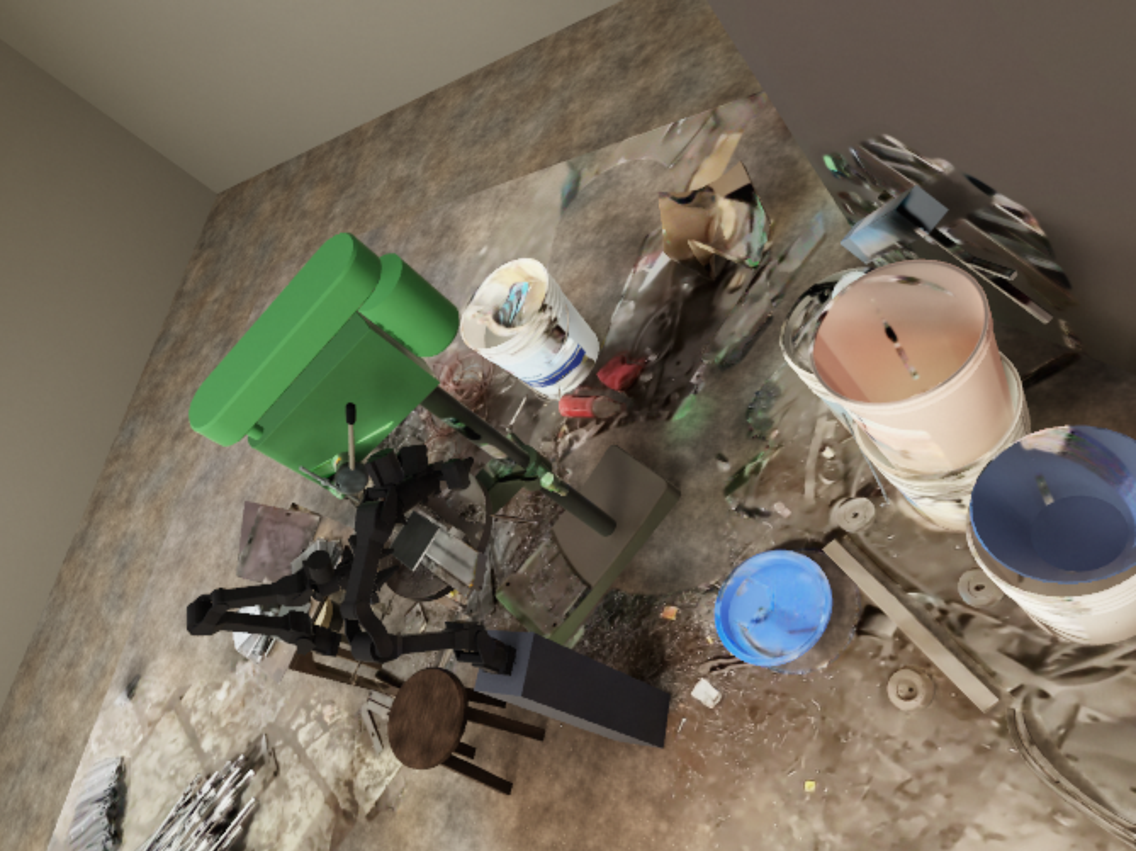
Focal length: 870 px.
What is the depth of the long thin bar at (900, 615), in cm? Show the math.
Physical span ≈ 51.5 cm
Edges: (828, 543), (993, 708)
Apparent span = √((993 - 828)² + (708 - 543)²) = 233 px
Distance from the camera = focal length × physical span / apparent span = 870 × 51.5 / 233 = 192.3 cm
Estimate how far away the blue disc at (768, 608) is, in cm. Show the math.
Physical span ≈ 29.3 cm
Edges: (714, 608), (832, 608)
Apparent span = 832 - 714 = 118 px
Distance from the camera = focal length × physical span / apparent span = 870 × 29.3 / 118 = 216.0 cm
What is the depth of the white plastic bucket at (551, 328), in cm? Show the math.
Physical span ≈ 47.5 cm
Edges: (482, 282), (581, 382)
Apparent span = √((581 - 482)² + (382 - 282)²) = 141 px
Distance from the camera = focal length × physical span / apparent span = 870 × 47.5 / 141 = 293.1 cm
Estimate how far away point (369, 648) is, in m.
1.632
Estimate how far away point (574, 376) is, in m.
2.955
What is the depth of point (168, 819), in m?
3.283
